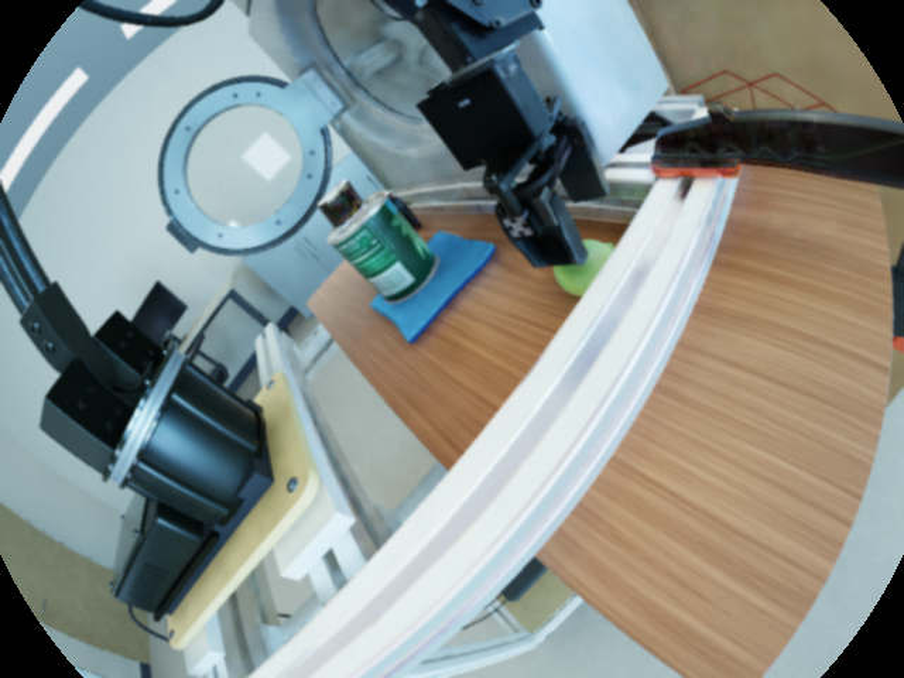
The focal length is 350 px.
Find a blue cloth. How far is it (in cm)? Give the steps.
Position in the image: (458, 253)
Endpoints: (393, 321), (469, 240)
Size in the image = √((469 − 393)² + (321 − 240)²) = 111 px
Real size ≈ 10.3 cm
Depth = focal length × real size / size in the image = 350 × 10.3 / 111 = 32.5 cm
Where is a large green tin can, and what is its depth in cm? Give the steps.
Position in the image: (394, 257)
Endpoints: (360, 274), (412, 226)
Size in the image = √((412 − 360)² + (274 − 226)²) = 71 px
Real size ≈ 6.2 cm
Depth = focal length × real size / size in the image = 350 × 6.2 / 71 = 30.6 cm
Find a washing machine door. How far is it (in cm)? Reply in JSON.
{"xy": [256, 168], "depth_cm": 36.2}
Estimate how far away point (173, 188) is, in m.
0.317
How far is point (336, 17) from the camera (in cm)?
27.4
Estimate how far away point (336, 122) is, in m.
0.388
